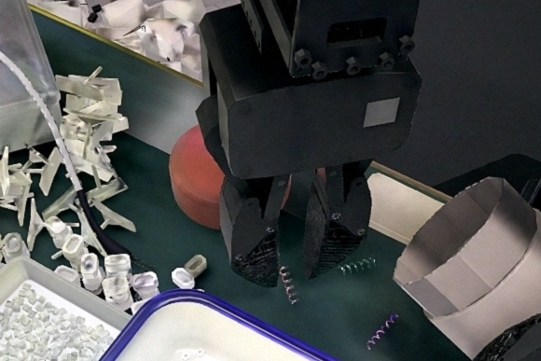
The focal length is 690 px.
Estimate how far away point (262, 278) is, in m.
0.388
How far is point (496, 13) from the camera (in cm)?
182.5
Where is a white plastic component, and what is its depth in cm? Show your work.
Position in the image: (116, 260)
Edge pixels: (104, 264), (130, 261)
Span in the image = √((130 − 104)² + (264 − 261)²) = 26 px
Actual span ≈ 1.5 cm
Distance from the camera = focal length × actual span ÷ span in the image = 690 × 1.5 ÷ 26 = 39.8 cm
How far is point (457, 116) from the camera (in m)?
1.599
